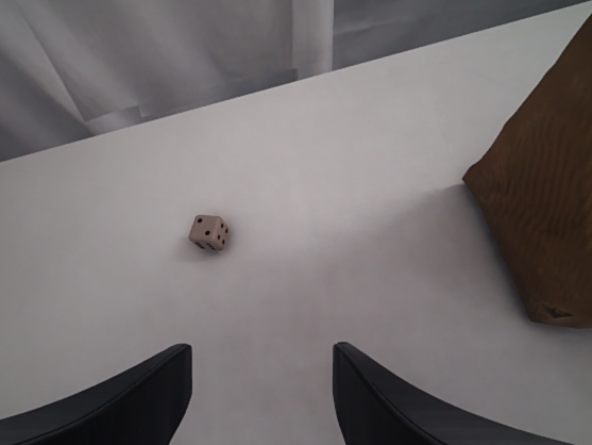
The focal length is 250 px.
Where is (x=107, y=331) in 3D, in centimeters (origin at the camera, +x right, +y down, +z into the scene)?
(-18.9, 10.7, 23.7)

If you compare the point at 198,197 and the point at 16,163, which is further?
the point at 16,163

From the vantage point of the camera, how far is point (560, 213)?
0.171 metres

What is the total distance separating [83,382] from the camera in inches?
8.62

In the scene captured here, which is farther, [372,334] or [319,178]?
[319,178]

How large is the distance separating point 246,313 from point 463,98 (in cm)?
37.1

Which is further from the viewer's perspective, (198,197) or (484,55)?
(484,55)

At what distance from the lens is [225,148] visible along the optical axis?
333mm

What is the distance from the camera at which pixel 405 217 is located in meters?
0.259

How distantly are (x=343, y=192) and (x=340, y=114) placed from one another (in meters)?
0.128

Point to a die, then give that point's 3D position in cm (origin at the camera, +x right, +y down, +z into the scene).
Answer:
[204,226], at (-9.5, 0.3, 24.4)

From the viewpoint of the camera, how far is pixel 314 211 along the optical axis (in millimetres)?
273

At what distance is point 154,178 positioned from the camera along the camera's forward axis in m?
0.323

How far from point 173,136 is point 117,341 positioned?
275mm

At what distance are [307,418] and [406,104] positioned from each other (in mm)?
362

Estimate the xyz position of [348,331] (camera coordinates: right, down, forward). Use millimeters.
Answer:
(43, 92, 218)

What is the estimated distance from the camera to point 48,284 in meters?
0.267

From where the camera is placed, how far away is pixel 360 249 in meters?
0.249
